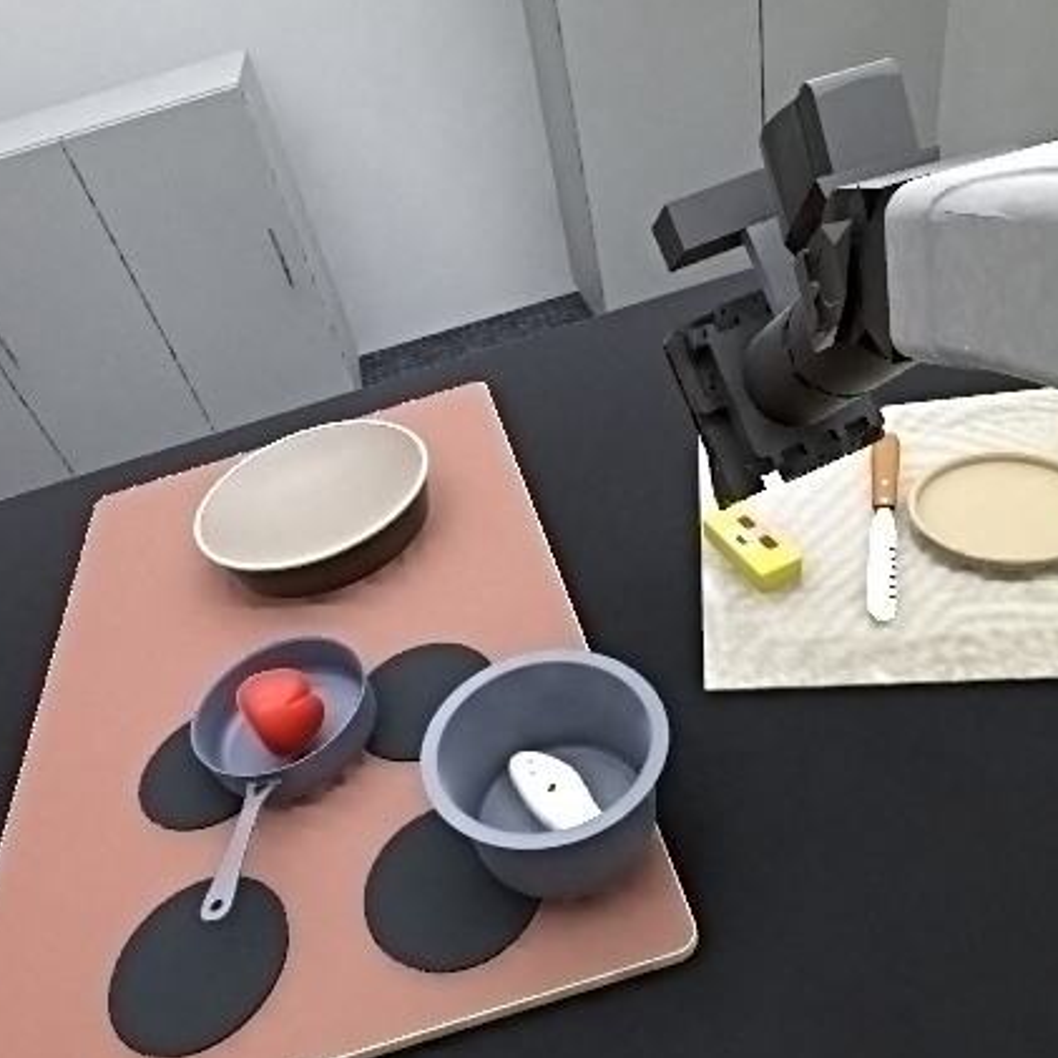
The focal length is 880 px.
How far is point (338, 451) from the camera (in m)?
0.806
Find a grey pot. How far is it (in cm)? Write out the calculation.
Position in the image: (621, 717)
Edge pixels: (475, 673), (642, 856)
Apparent span = √((642 − 475)² + (856 − 673)²) = 248 px
True span ≈ 13.4 cm
Depth = focal length × true span / apparent span = 880 × 13.4 / 248 = 47.5 cm
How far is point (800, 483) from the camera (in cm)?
69.0
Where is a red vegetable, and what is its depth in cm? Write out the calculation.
Position in the image: (262, 699)
Edge pixels: (259, 673), (307, 745)
Apparent span = √((307 − 259)² + (745 − 673)²) = 87 px
True span ≈ 5.5 cm
Depth = focal length × true span / apparent span = 880 × 5.5 / 87 = 55.6 cm
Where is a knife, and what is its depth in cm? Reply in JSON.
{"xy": [880, 478], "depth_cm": 65.7}
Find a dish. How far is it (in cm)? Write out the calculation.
Position in the image: (277, 536)
Edge pixels: (208, 555), (426, 467)
Apparent span = √((426 − 208)² + (555 − 467)²) = 235 px
True span ≈ 19.0 cm
Depth = focal length × true span / apparent span = 880 × 19.0 / 235 = 71.1 cm
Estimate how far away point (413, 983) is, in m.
0.458
